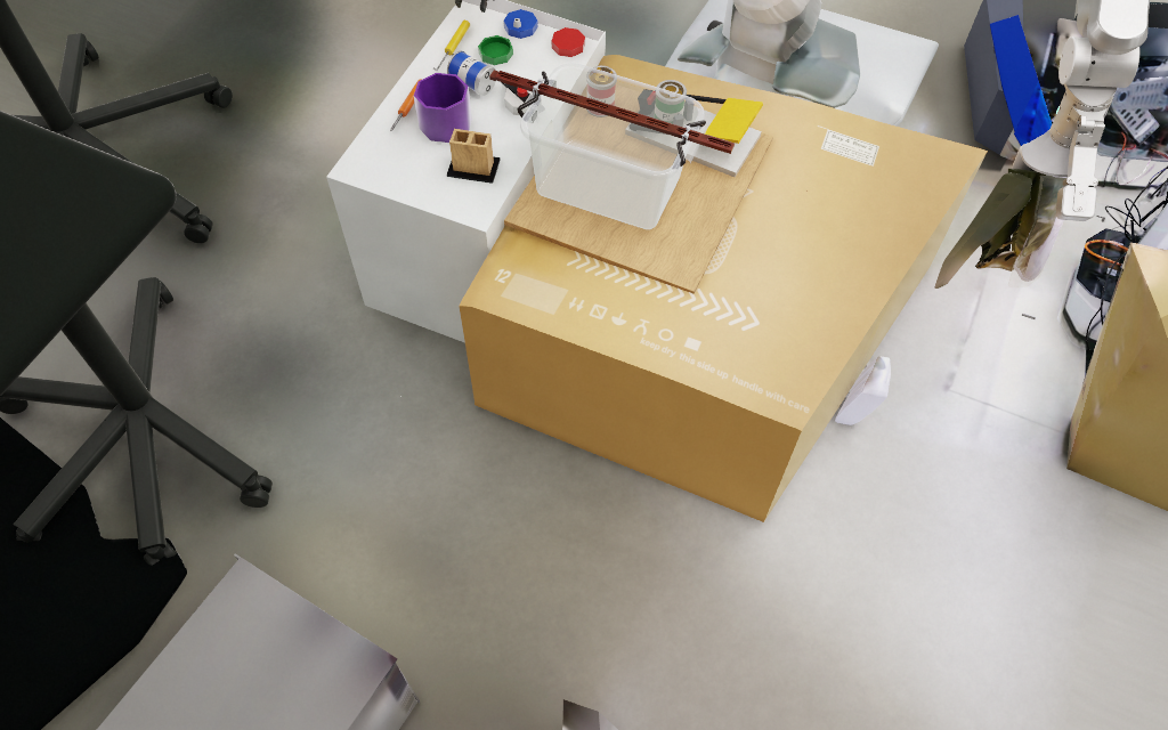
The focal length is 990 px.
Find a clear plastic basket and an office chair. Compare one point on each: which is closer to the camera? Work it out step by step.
Clear plastic basket: at (617, 152), depth ≈ 172.0 cm
Office chair: at (108, 211), depth ≈ 131.5 cm
Depths: 131.5 < 172.0
Closer: office chair
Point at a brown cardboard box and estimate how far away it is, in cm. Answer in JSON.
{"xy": [746, 366], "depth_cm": 150.4}
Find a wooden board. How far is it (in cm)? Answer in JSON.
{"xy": [684, 226], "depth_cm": 164.0}
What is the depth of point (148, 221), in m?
1.341
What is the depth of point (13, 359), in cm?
121.1
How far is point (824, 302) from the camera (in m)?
1.571
